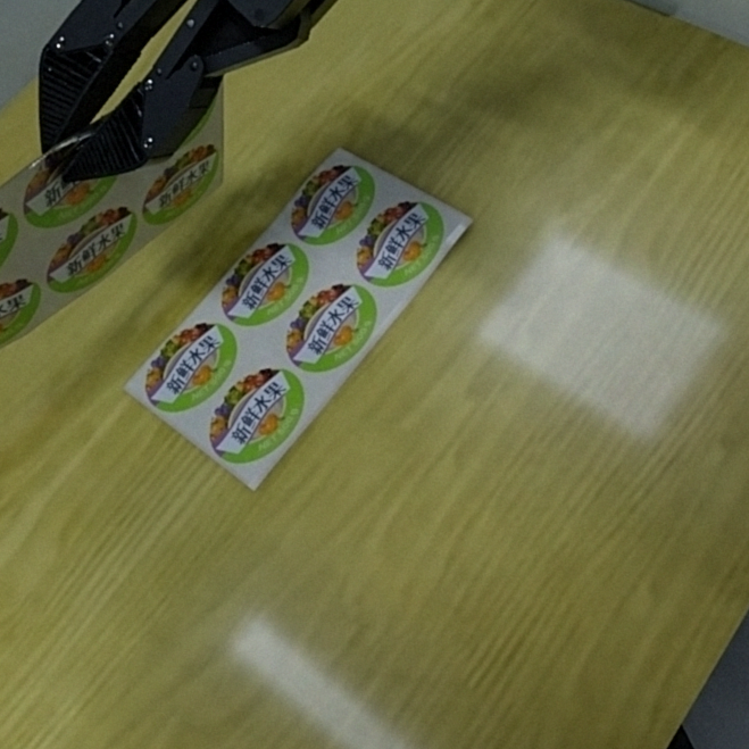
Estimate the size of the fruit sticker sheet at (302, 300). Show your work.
Real size ≈ 22.0 cm
Edge pixels: (188, 439), (402, 180)
Size in the image = √((402 − 188)² + (439 − 180)²) = 336 px
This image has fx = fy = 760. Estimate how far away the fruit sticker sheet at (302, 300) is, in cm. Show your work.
Depth = focal length × real size ÷ size in the image = 760 × 22.0 ÷ 336 = 49.8 cm
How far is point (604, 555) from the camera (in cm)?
40.2
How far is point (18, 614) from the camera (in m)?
0.428
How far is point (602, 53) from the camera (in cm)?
52.9
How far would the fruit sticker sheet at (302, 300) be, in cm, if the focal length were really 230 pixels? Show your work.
Depth = focal length × real size ÷ size in the image = 230 × 22.0 ÷ 336 = 15.1 cm
